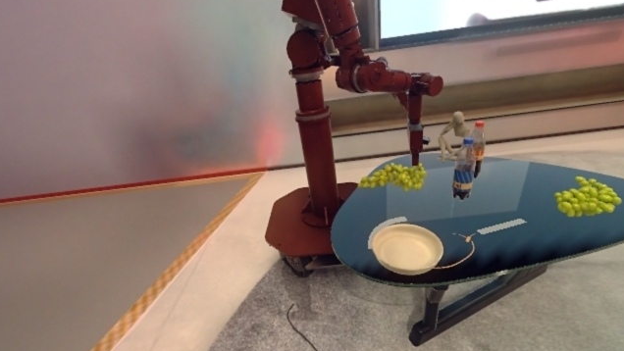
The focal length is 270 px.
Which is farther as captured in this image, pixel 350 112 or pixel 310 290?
pixel 350 112

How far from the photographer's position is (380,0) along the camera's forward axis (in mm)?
1874

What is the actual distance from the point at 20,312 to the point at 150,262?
0.569 meters

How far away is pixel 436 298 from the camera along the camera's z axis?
76.6 cm

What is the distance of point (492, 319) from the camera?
92.6cm

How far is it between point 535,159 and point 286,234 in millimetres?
1960

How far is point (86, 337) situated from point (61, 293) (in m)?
0.436

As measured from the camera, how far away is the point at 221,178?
243.5cm

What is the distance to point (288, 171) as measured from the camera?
2383 millimetres

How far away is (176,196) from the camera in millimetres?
2242

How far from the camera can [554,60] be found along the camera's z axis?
1.996 m

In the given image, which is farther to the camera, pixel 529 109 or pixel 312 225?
pixel 529 109

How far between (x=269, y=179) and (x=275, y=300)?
1.247 m

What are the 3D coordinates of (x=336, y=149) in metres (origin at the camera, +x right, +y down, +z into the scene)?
(0.214, -0.217, 2.342)

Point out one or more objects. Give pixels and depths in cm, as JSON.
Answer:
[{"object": "beige round plate", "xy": [395, 242], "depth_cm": 81.7}, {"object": "beige figurine", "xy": [458, 121], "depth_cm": 119.5}, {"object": "blue cap cola bottle", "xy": [469, 164], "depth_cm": 89.9}]

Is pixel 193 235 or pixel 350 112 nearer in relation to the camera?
pixel 193 235

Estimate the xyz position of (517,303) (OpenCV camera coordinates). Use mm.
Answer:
(783, 489, 964)

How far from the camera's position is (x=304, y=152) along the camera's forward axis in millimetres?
1123
